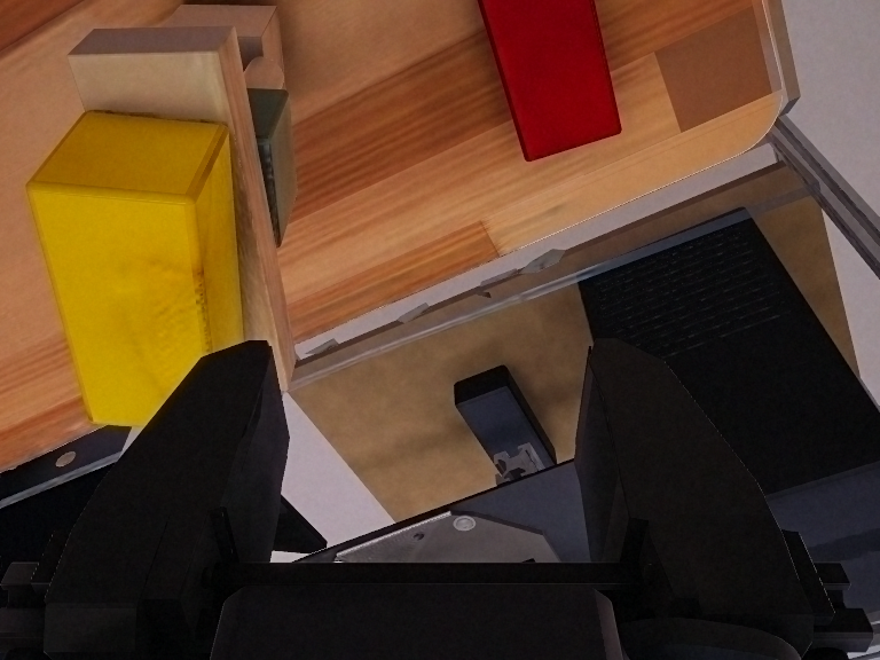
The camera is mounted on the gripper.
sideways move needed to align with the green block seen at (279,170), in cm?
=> Left: 3.7cm
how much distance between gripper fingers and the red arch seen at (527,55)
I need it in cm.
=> Approx. 12.7cm
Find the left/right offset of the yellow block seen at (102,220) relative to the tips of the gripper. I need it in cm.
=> Left: 5.7cm
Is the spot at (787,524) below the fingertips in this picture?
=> Yes
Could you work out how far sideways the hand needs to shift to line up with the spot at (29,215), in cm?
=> Left: 14.5cm
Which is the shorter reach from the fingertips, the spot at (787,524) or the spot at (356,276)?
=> The spot at (356,276)
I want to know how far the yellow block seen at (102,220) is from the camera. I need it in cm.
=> Approx. 13.7cm
